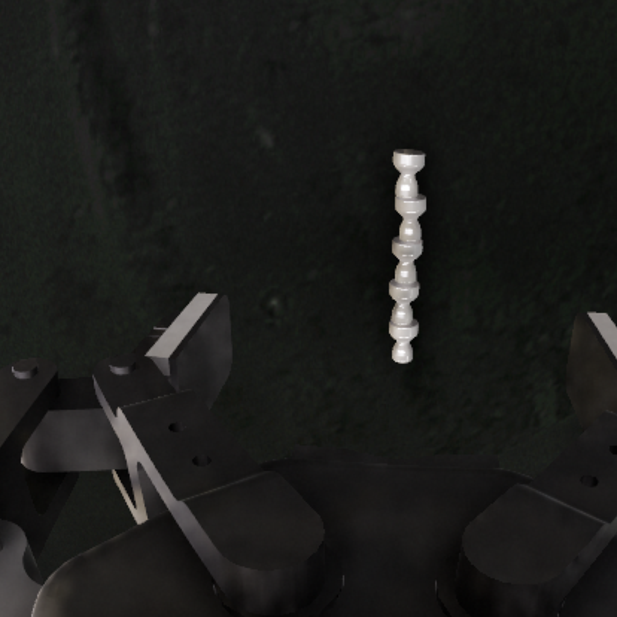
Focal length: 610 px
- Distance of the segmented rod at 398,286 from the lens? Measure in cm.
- ~21.7 cm
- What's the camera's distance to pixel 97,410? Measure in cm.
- ~10.7 cm
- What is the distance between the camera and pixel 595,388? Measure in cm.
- ~12.1 cm
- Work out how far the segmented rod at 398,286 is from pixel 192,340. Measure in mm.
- ~107 mm
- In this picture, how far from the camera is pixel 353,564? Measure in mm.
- ~69 mm
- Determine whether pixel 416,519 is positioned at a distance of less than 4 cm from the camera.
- no
